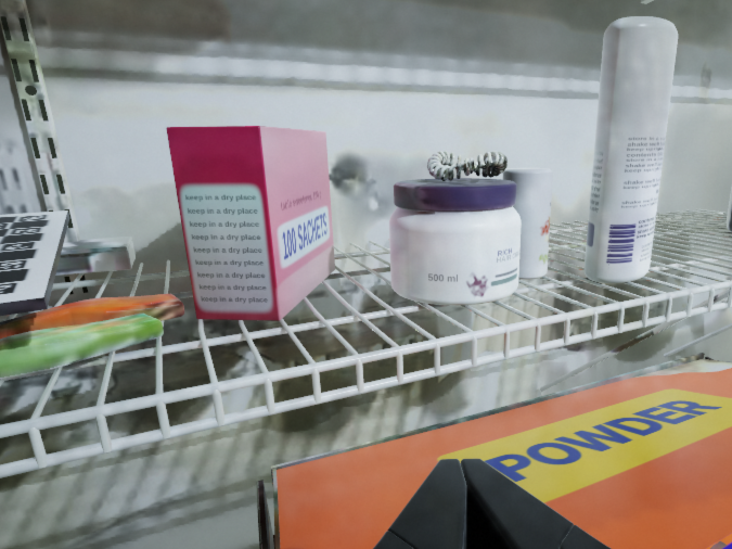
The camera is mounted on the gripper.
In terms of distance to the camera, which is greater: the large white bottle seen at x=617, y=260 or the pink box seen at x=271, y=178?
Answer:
Of the large white bottle seen at x=617, y=260 and the pink box seen at x=271, y=178, the one sitting further away is the large white bottle.
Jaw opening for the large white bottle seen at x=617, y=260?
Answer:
From the image, the width of the large white bottle seen at x=617, y=260 is estimated at 0.060 m.
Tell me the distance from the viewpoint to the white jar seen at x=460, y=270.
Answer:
Measured from the camera, the white jar seen at x=460, y=270 is 0.355 m away.
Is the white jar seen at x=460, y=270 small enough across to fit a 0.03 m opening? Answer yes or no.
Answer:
No.
